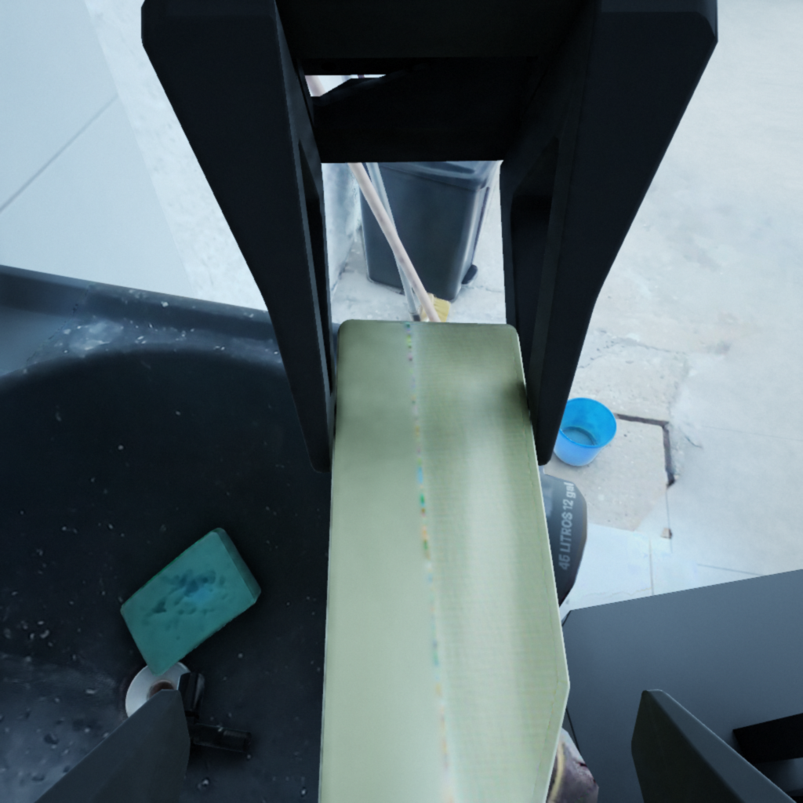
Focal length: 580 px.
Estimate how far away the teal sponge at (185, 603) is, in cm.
49.5
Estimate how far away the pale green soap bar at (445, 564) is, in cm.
9.3
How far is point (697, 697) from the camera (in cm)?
98.6
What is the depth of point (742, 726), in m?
0.96
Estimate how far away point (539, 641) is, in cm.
8.3
